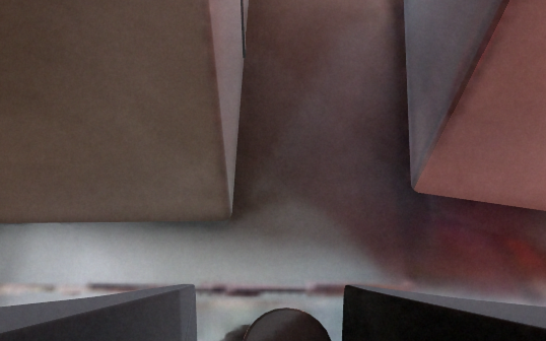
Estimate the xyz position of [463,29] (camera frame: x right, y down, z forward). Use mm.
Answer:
(35, -26, 88)

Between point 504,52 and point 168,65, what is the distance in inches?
2.08

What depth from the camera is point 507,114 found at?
3.45 inches

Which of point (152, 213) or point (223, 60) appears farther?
point (152, 213)

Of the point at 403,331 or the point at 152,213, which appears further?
the point at 152,213

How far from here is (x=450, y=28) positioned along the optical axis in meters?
0.097

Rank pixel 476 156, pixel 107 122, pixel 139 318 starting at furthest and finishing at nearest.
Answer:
pixel 476 156 > pixel 107 122 > pixel 139 318

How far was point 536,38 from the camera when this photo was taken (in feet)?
0.241

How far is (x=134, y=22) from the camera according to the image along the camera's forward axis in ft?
0.203

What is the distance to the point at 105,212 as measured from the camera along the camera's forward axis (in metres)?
0.104

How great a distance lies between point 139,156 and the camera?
87mm

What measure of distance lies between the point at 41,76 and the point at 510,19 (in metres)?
0.070

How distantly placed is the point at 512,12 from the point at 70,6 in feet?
0.203

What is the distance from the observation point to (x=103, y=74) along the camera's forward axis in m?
0.069

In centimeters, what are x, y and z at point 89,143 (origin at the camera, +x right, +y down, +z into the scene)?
(-3.3, -0.5, 8.3)

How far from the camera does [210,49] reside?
6.7 centimetres

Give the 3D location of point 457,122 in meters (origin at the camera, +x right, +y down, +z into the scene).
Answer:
(0.035, -0.009, 0.091)

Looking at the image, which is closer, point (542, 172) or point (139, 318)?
point (139, 318)

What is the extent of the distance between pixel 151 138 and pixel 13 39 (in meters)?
0.026

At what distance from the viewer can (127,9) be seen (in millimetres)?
60

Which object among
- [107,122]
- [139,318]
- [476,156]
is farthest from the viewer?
[476,156]

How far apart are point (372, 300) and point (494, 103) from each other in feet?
0.148
